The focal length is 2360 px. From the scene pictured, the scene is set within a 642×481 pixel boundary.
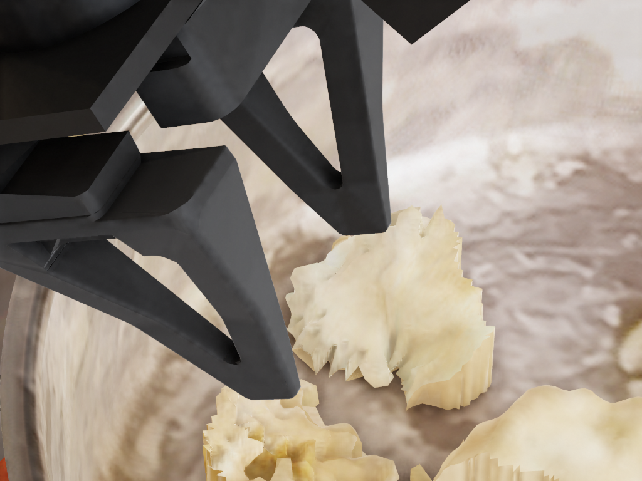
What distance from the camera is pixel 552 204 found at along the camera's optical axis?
70.2cm

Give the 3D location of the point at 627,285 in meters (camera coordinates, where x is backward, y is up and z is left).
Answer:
(-0.682, -0.013, -0.088)

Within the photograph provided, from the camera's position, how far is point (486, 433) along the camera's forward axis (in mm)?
603

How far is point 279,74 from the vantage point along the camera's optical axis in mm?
647

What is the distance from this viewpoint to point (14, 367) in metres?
0.547

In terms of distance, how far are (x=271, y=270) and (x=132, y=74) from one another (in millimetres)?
238

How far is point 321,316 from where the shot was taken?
0.664 m

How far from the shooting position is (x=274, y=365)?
1.671 ft

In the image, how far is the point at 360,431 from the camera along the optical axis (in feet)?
2.130

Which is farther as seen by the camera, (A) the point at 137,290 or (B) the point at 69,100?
(A) the point at 137,290

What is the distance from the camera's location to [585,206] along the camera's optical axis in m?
0.701

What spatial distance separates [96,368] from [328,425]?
70 mm

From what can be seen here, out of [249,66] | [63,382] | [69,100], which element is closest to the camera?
[69,100]

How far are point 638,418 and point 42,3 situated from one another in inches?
8.24

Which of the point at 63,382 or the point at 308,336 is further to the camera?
the point at 308,336

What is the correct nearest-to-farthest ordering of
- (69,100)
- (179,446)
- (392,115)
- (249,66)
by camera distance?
(69,100)
(249,66)
(179,446)
(392,115)

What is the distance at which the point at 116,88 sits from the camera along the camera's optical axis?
0.447m

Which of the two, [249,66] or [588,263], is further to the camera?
[588,263]

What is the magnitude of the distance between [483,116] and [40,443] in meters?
0.218

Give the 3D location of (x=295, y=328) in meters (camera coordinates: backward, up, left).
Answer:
(-0.666, -0.025, 0.007)

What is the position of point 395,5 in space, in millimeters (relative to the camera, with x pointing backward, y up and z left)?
(-431, 43, -14)

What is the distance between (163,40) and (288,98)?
19.9 cm

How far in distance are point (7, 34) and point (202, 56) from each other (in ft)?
0.132
